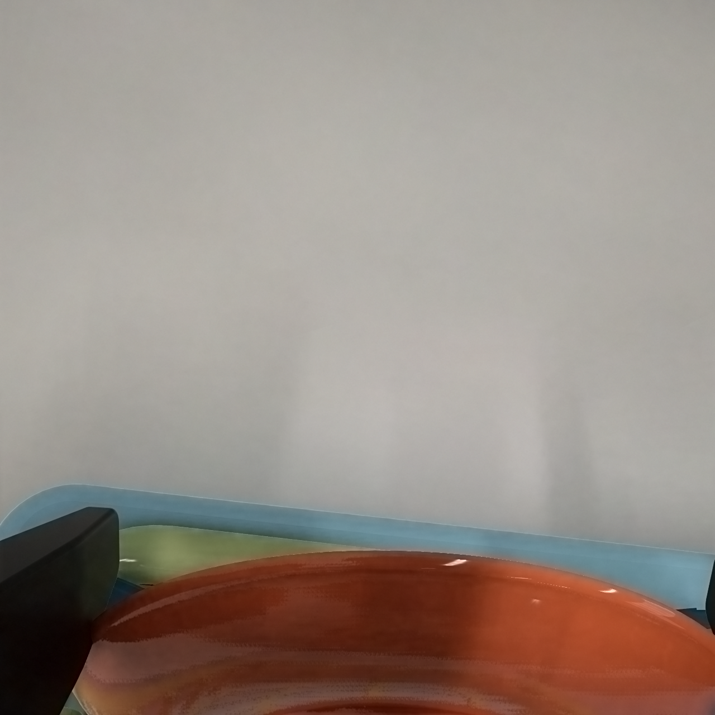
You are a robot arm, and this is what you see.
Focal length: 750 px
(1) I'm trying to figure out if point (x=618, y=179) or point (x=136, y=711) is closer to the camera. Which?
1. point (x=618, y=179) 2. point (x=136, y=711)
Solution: 2.
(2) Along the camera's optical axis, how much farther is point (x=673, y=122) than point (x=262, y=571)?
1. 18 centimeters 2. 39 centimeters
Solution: 2.
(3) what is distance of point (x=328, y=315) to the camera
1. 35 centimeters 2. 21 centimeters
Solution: 1.
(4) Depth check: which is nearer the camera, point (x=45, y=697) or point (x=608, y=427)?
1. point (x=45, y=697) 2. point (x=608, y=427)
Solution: 1.
